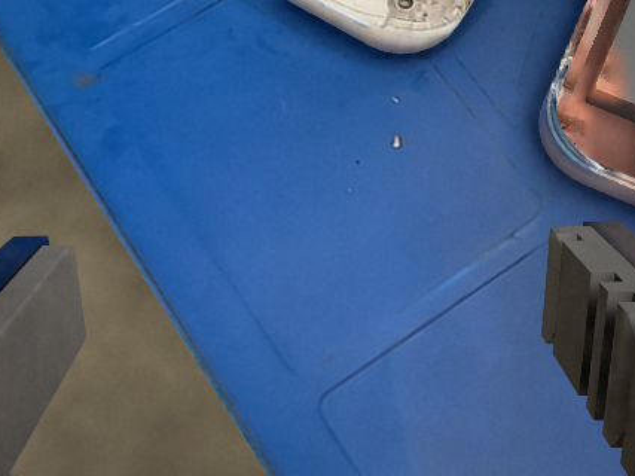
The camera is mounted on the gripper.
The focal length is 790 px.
Q: Depth to the point at (299, 342), please. Use cm.
A: 20.9 centimeters.
Q: Depth to the point at (376, 195), please. Use cm.
A: 22.2 centimeters.
Q: Depth to the point at (475, 267), please. Use cm.
A: 21.6 centimeters.
Q: Depth to the point at (360, 357), please. Use cm.
A: 20.8 centimeters.
Q: Depth to the point at (365, 327), please. Use cm.
A: 21.0 centimeters.
Q: Depth to the point at (442, 192), please. Use cm.
A: 22.2 centimeters.
Q: From this vantage point, how far off is the point at (342, 121) (cm)?
A: 22.9 centimeters.
Q: Give an estimate of the distance between the point at (442, 192) and the point at (376, 195). Use cm.
A: 1.8 centimeters.
